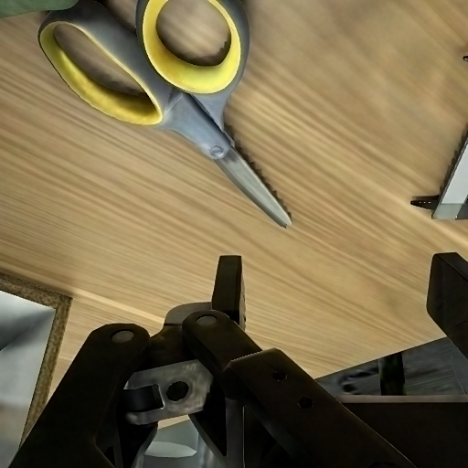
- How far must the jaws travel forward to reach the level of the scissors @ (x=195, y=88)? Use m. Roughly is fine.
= 0.10
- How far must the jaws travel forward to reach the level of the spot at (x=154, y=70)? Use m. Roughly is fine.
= 0.09
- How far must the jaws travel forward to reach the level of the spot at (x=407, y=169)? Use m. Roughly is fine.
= 0.14
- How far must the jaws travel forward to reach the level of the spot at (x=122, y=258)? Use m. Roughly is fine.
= 0.22
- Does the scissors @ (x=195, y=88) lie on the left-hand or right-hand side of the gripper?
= left
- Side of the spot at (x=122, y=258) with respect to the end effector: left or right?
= left
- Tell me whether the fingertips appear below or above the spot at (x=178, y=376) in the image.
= above
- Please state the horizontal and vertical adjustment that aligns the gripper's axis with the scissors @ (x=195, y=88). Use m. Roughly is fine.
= left: 0.05; up: 0.05
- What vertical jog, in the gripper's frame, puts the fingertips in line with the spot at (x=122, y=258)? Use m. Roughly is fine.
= down: 0.10
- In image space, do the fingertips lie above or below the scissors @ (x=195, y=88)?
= below
